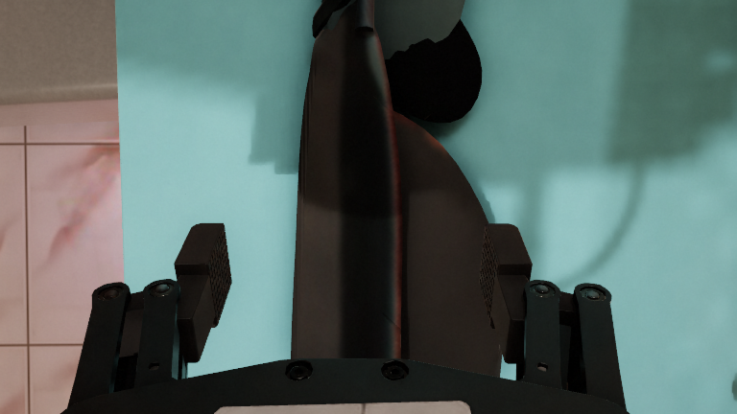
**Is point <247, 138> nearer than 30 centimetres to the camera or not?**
Yep

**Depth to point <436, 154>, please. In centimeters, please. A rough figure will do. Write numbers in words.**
Twenty centimetres

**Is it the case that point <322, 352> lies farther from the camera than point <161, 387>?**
Yep

